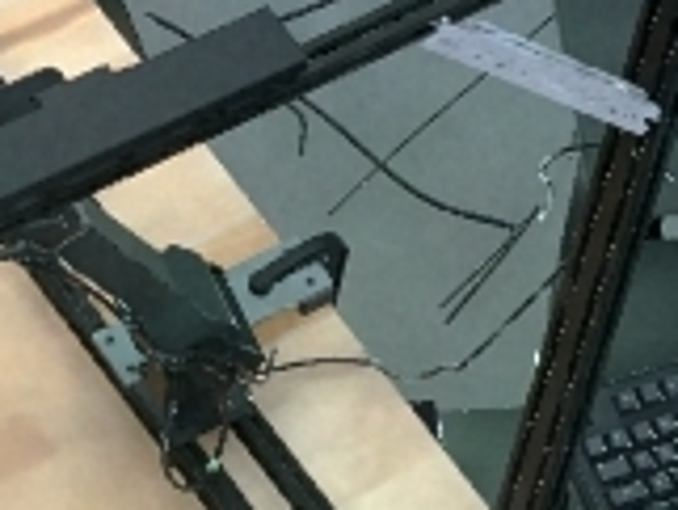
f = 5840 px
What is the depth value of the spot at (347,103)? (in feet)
around 18.2 feet

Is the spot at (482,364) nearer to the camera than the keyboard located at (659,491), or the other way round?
the keyboard located at (659,491)

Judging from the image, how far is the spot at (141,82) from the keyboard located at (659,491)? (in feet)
around 4.0 feet

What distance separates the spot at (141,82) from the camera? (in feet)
around 10.3 feet

